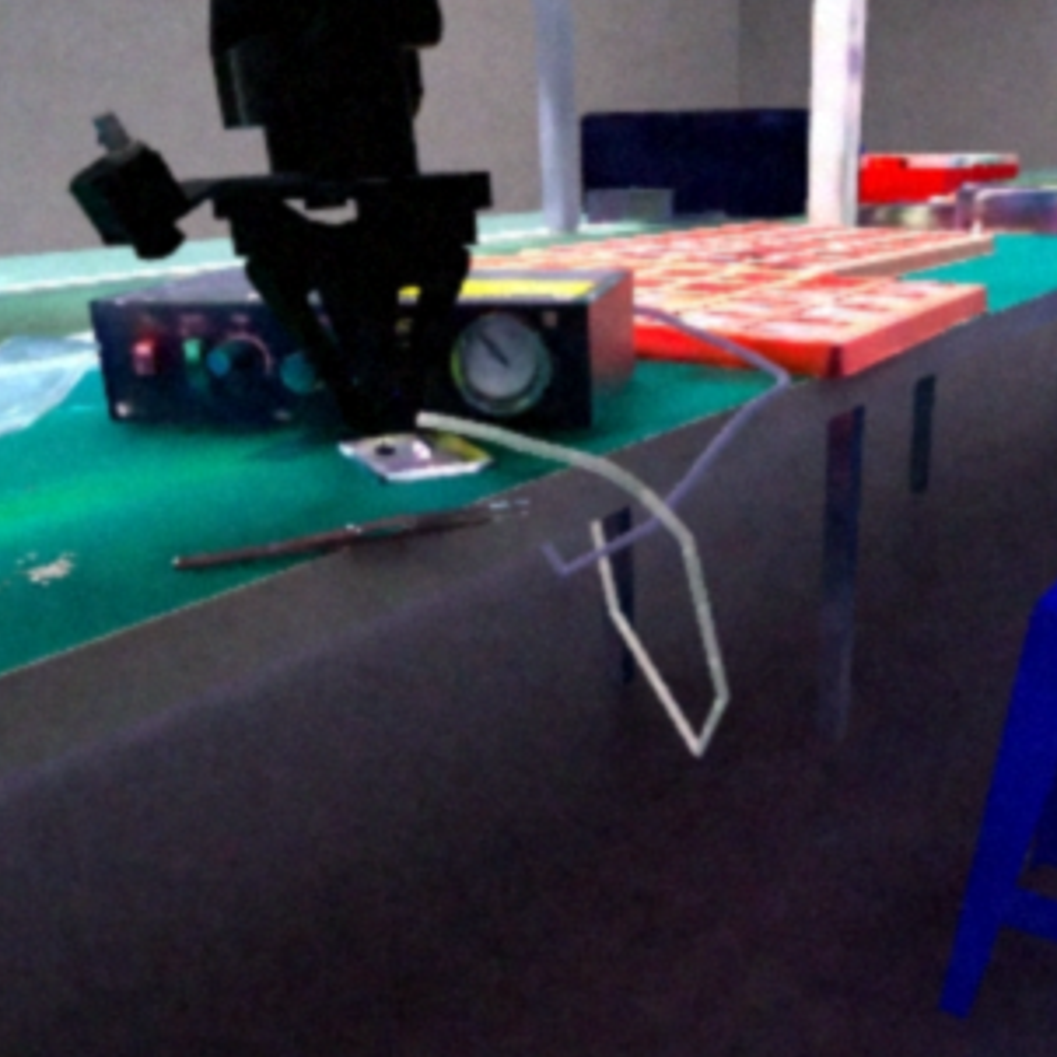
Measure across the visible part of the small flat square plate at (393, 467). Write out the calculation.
Real span ≈ 5.4 cm
Edges: (353, 464), (478, 449)
Span in pixels = √((478 - 353)² + (464 - 449)²) = 126 px
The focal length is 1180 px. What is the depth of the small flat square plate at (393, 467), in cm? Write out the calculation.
Distance = focal length × real span / span in pixels = 1180 × 5.4 / 126 = 50.6 cm
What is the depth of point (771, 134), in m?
2.009
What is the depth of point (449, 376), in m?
0.549
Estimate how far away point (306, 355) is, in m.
0.490
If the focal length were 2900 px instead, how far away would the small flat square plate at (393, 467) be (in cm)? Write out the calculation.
Distance = focal length × real span / span in pixels = 2900 × 5.4 / 126 = 124.3 cm
